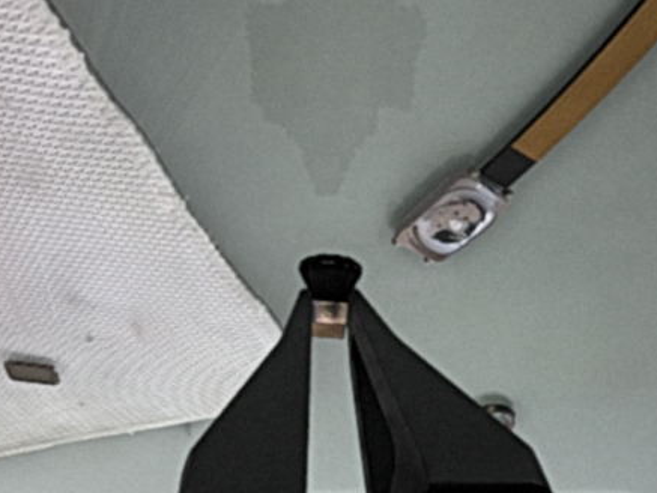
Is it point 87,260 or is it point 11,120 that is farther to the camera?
point 87,260

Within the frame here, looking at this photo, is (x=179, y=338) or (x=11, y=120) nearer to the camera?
(x=11, y=120)

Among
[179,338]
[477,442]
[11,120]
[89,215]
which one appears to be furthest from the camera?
[179,338]

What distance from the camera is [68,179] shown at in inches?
6.40

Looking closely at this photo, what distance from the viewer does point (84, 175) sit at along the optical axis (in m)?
0.161

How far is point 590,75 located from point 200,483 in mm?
144

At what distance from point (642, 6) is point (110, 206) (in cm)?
18.6

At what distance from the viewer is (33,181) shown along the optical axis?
16.3cm

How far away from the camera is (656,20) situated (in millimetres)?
125

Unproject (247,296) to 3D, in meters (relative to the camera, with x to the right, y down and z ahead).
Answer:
(-0.039, 0.020, 0.212)

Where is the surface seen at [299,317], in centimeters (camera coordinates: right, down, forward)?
(-0.9, 1.7, 12.6)

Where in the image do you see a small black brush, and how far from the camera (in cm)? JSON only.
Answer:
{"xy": [328, 292], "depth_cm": 14.5}

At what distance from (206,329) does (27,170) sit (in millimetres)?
111

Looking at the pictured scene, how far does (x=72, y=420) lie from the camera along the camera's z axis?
0.297 metres

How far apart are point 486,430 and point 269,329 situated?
6.09 inches

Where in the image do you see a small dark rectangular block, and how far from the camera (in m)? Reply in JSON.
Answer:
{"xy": [39, 373], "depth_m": 0.252}

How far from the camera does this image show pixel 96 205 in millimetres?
172

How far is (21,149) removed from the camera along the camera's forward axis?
15.3cm

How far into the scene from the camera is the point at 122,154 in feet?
0.508
